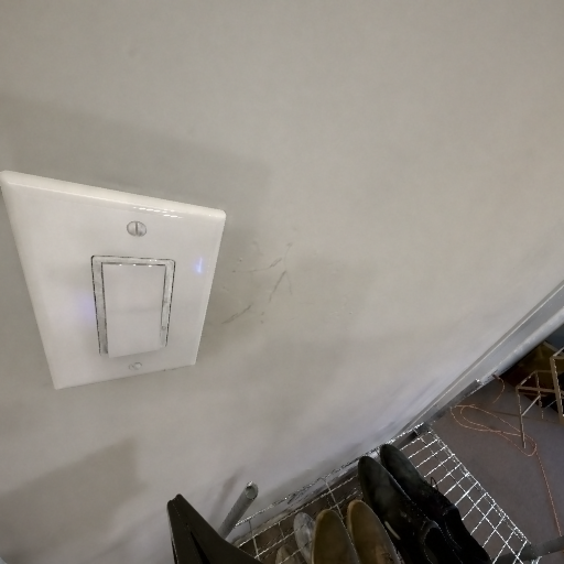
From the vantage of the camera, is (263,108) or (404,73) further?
(404,73)

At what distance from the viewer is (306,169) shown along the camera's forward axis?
0.429 ft

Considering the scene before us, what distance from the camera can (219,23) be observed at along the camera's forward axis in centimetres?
8.2

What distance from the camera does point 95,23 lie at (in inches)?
2.78

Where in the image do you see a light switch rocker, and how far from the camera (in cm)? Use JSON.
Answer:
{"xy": [134, 288], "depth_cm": 11.5}

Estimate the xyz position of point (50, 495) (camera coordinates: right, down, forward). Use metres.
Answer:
(-0.200, 0.184, 0.195)

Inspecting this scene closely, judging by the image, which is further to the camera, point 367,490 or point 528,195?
point 367,490

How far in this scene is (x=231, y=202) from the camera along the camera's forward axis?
122mm

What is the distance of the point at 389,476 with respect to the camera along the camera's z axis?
0.667 metres

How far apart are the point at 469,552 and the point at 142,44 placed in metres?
1.081

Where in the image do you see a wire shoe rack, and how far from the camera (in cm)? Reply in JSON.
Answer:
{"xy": [248, 495], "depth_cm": 38.7}

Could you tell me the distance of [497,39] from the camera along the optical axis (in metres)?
0.139

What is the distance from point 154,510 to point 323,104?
0.509 meters

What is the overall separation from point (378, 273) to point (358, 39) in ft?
0.581

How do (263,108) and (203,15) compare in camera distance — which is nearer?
(203,15)

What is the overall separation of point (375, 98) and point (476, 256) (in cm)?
30.6

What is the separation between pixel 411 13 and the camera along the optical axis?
0.110m

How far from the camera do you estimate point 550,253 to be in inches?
19.79

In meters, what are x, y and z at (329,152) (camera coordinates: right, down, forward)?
(0.028, -0.075, 0.131)
